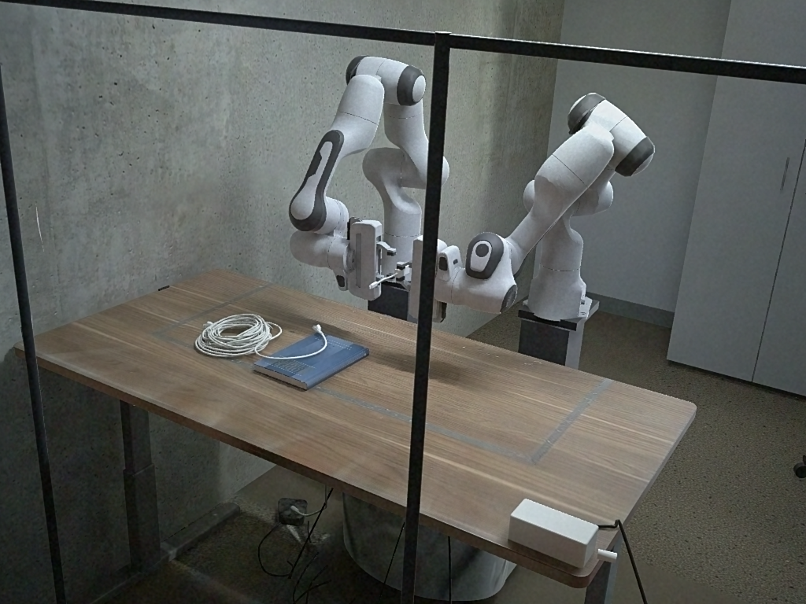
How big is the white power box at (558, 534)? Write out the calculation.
Real size ≈ 14.8 cm
Edge pixels: (510, 515), (594, 549)
Size in pixels = √((594 - 510)² + (549 - 515)²) = 91 px
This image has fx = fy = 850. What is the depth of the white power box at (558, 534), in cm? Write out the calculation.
Depth = focal length × real size / size in pixels = 850 × 14.8 / 91 = 138.2 cm
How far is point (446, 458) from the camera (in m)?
1.669
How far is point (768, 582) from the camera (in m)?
2.675
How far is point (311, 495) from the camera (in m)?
2.993
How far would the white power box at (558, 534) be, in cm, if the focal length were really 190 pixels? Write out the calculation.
Depth = focal length × real size / size in pixels = 190 × 14.8 / 91 = 30.9 cm
